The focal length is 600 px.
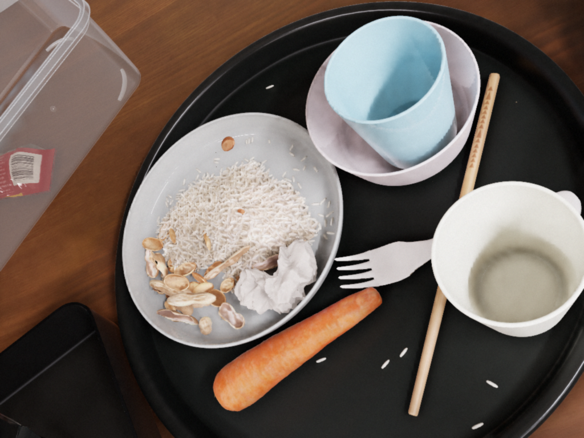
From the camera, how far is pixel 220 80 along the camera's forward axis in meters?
0.508

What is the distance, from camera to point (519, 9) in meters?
0.444

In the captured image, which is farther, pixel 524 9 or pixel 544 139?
pixel 524 9

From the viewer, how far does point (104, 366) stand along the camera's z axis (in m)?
0.474

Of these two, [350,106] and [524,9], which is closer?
[350,106]

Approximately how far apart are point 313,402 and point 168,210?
0.656 ft

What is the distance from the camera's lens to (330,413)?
0.391 metres

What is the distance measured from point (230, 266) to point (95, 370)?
14.2 cm

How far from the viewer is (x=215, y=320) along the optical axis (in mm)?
444

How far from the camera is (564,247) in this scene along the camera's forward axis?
33.1cm

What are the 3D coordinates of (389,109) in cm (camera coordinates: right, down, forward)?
(7.1, -7.9, 43.6)

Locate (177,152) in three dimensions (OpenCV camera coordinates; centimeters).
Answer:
(-9.5, -5.5, 49.7)

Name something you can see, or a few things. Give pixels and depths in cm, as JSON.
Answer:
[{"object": "white crumpled tissue", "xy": [282, 296], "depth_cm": 40.6}, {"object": "long orange scrap", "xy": [234, 381], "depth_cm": 39.1}, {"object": "white fork", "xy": [413, 254], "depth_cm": 39.6}, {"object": "blue cup", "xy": [405, 115], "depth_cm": 34.2}, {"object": "white cup", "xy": [502, 236], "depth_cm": 36.1}]

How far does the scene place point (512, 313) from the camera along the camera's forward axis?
364mm

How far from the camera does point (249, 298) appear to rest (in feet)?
1.359

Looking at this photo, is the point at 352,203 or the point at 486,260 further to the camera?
the point at 352,203

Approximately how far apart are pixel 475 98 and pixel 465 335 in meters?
0.148

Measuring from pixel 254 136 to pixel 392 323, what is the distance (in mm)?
190
